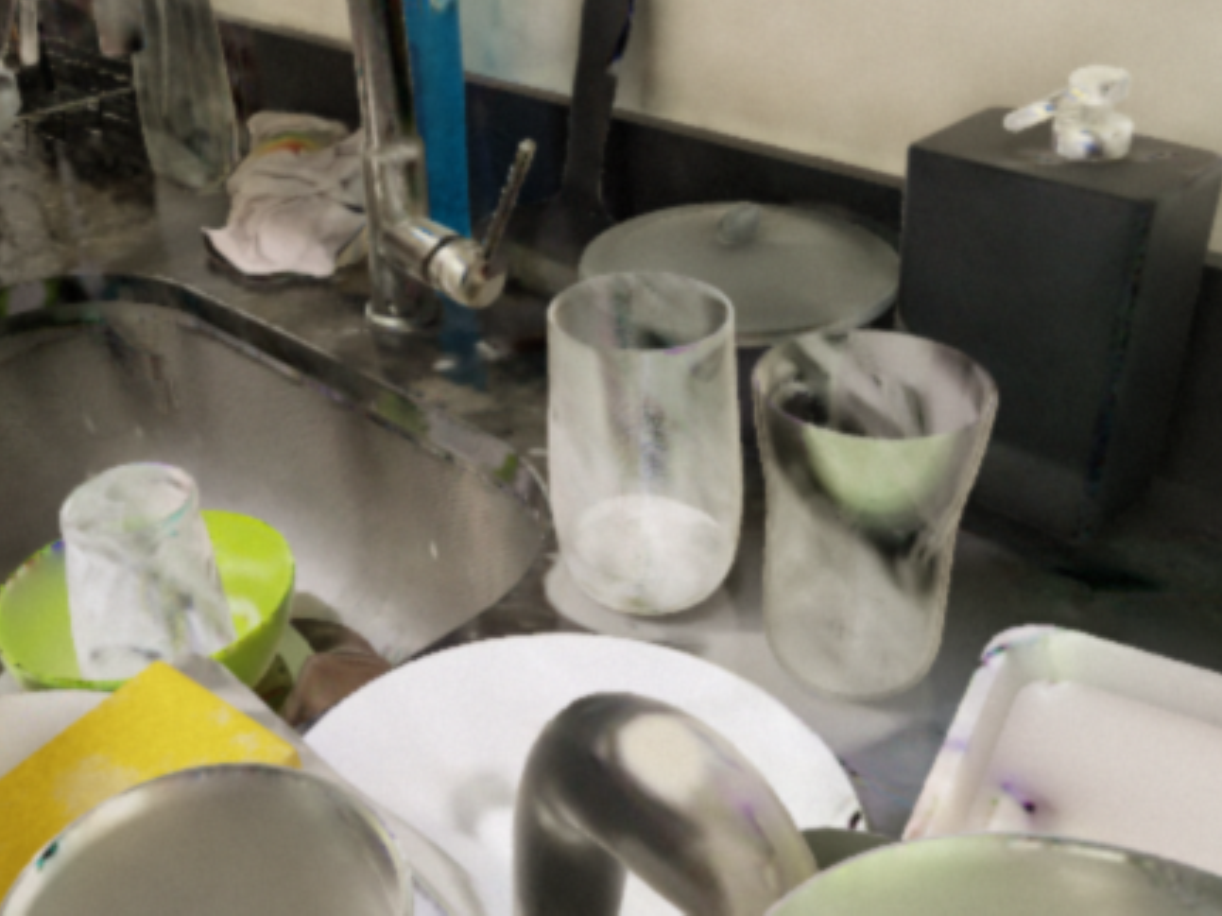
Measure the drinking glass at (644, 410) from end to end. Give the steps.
Real span ≈ 12.9 cm
Endpoints: (642, 272), (648, 614)
Span in the image = √((648 − 642)² + (614 − 272)²) = 342 px
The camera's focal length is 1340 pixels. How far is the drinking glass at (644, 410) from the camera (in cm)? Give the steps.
Depth = focal length × real span ÷ span in the image = 1340 × 12.9 ÷ 342 = 50.5 cm
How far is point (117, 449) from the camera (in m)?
0.899
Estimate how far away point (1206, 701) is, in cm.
40.9
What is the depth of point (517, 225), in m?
0.783
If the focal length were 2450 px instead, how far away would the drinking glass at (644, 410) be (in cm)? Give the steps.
Depth = focal length × real span ÷ span in the image = 2450 × 12.9 ÷ 342 = 92.4 cm
